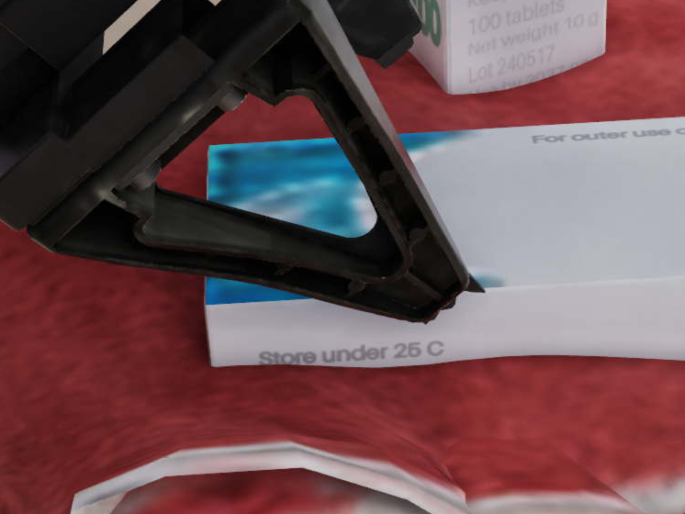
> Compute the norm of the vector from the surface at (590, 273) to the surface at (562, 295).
0.7 centimetres.
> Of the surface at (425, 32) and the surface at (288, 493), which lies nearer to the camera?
The surface at (288, 493).
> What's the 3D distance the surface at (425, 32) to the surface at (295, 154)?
6.5 centimetres.
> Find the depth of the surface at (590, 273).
40.2 centimetres.
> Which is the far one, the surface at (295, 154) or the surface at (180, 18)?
The surface at (295, 154).
